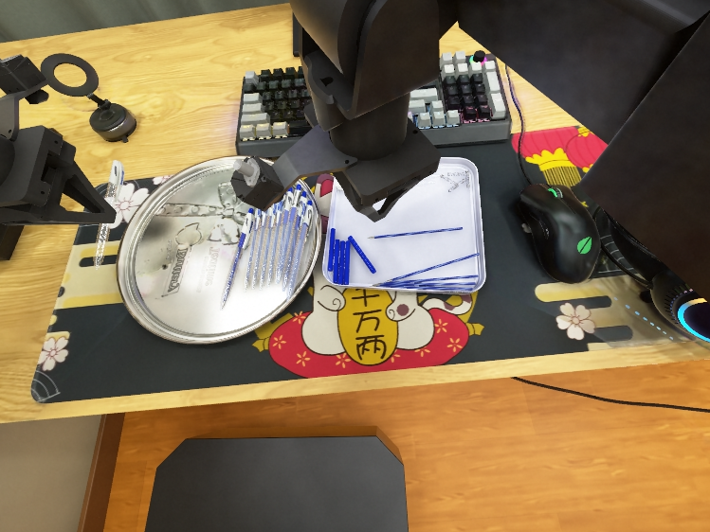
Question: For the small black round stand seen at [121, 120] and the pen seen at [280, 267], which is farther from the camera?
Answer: The small black round stand

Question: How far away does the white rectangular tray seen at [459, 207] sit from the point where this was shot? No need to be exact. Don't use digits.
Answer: Thirty-eight centimetres

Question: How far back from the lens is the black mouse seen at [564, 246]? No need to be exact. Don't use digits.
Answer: Thirty-one centimetres

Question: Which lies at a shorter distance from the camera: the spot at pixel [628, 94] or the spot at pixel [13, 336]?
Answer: The spot at pixel [628, 94]

